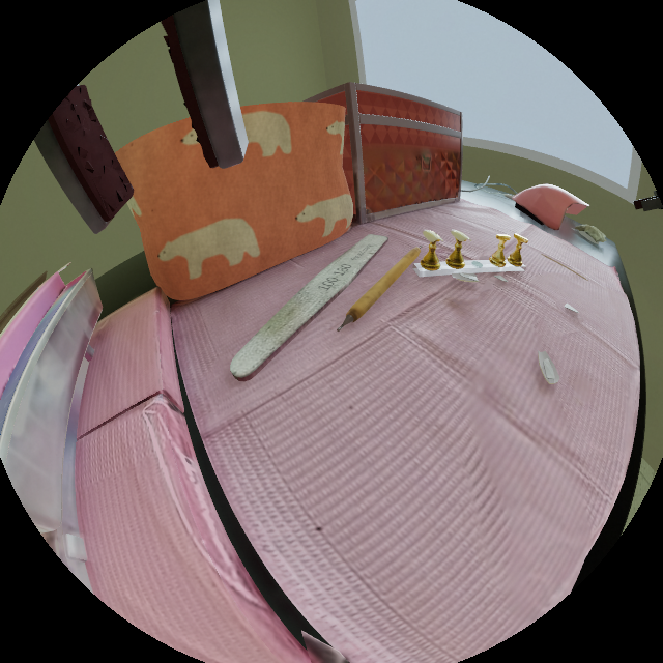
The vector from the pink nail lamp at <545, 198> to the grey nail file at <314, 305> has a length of 43.2 cm.
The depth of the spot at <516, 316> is 12.1 cm.
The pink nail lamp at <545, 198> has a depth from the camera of 25.0 cm.
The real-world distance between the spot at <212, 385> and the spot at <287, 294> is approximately 7.7 cm.
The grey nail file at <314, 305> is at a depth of 13.9 cm.
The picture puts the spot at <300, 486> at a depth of 7.1 cm.
